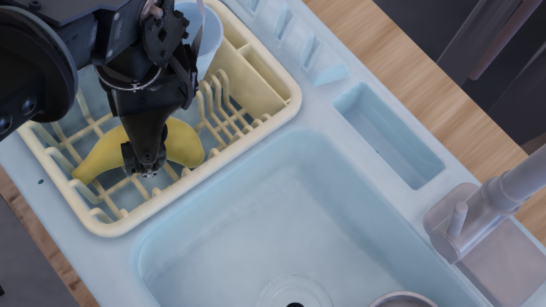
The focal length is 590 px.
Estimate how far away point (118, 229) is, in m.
0.390
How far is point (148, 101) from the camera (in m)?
0.382
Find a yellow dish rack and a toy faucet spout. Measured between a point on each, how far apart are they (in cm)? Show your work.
Yellow dish rack: at (239, 71), depth ≈ 46.2 cm
Toy faucet spout: at (526, 173), depth ≈ 33.8 cm
Offset across the image ≈ 18.8 cm
Depth offset = 46.2 - 33.8 = 12.4 cm
Straight-line distance = sqrt(offset across the image^2 + depth offset^2) = sqrt(18.8^2 + 12.4^2) = 22.5 cm
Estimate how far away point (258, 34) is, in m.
0.472
